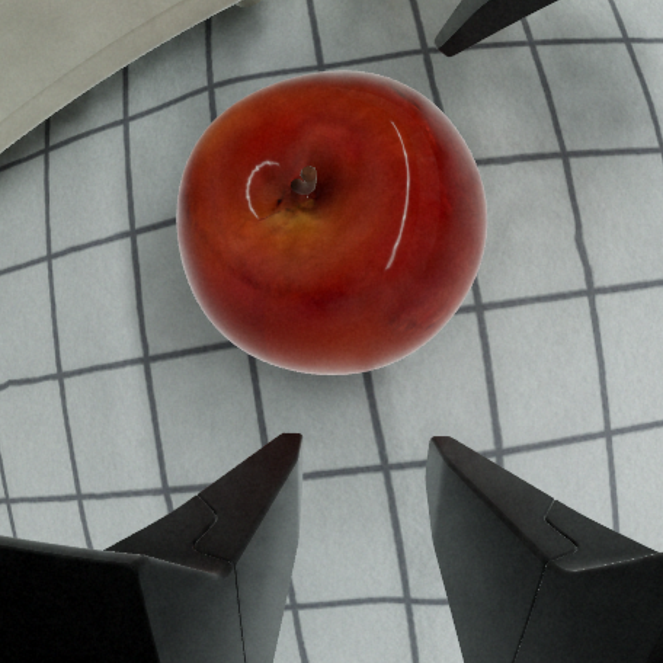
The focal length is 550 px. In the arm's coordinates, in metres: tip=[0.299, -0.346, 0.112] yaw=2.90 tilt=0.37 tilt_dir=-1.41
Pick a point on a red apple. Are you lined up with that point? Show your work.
Red apple: at (351, 195)
Where the gripper would land: (383, 424)
Gap right in the image ≈ -0.005 m
Gap up in the image ≈ 0.053 m
Image right, in the arm's axes = (cos(yaw), sin(yaw)) = (cos(2.90), sin(2.90)) = (-0.971, 0.239)
Image up, in the arm's axes = (-sin(yaw), cos(yaw)) = (-0.239, -0.971)
Move = gap right * image right + gap up * image up = -0.005 * (-0.971, 0.239) + 0.053 * (-0.239, -0.971) = (-0.008, -0.053) m
Goal = tip + move = (0.299, -0.346) + (-0.008, -0.053) = (0.291, -0.399) m
Length of the move = sqrt((-0.008)^2 + (-0.053)^2) = 0.054 m
Lined up (within 0.02 m)? 0.054 >= 0.02, so no
